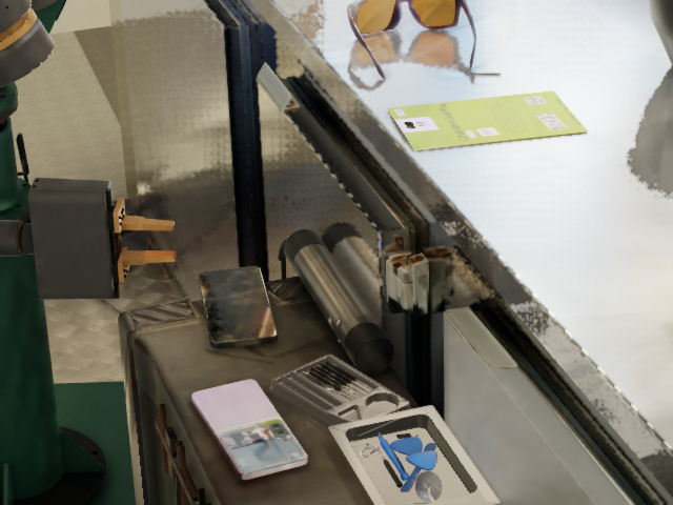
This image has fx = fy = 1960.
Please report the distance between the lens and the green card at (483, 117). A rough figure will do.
It's 7 feet away.
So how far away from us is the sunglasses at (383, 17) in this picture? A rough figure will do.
Estimated at 8 feet.
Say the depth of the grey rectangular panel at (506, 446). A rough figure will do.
That's 6 feet.
